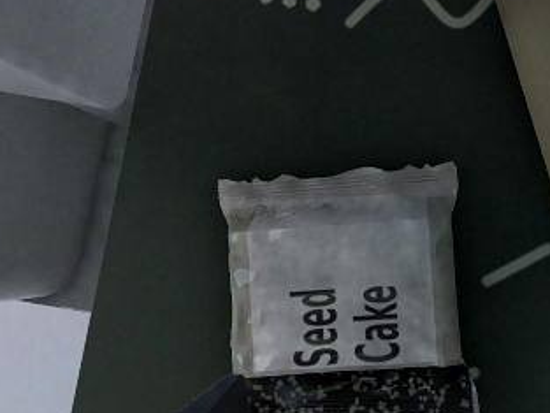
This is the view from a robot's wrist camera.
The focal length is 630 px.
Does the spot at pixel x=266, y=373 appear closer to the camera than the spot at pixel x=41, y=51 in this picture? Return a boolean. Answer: True
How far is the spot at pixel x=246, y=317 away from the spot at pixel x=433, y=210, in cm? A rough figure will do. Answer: About 6 centimetres.
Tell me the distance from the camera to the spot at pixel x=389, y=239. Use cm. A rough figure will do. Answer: About 19 centimetres.
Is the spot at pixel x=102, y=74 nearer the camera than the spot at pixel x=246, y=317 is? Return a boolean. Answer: False
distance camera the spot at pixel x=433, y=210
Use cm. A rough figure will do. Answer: About 19 centimetres.
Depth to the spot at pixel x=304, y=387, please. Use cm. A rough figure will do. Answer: About 20 centimetres.
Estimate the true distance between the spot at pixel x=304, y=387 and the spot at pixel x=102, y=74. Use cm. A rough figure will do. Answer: About 22 centimetres.
